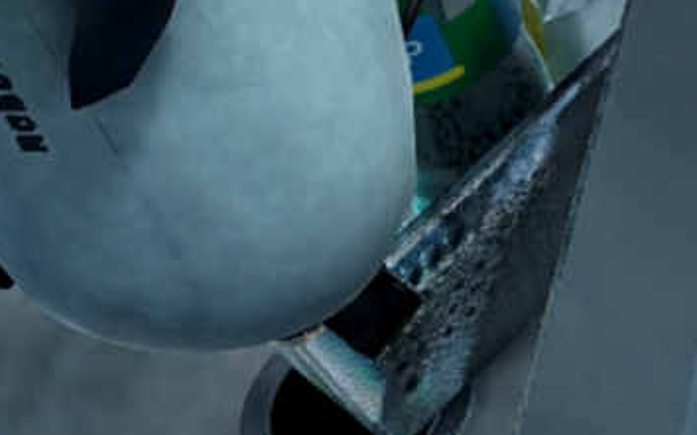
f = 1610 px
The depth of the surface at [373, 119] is 312 mm.
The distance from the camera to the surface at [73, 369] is 811 mm.
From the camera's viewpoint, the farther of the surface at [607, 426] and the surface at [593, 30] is the surface at [593, 30].
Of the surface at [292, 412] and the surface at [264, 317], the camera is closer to the surface at [264, 317].
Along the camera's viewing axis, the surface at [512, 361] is 715 mm out.
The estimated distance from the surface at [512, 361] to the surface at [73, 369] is 232 mm.
